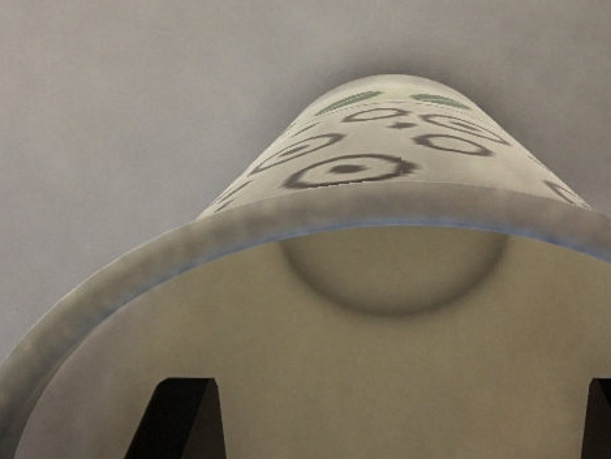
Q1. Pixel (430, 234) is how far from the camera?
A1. Roughly 17.6cm

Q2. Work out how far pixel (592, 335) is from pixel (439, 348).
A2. Roughly 4.7cm

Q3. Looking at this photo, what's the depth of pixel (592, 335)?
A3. Roughly 13.0cm

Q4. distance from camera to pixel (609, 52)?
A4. Roughly 16.5cm

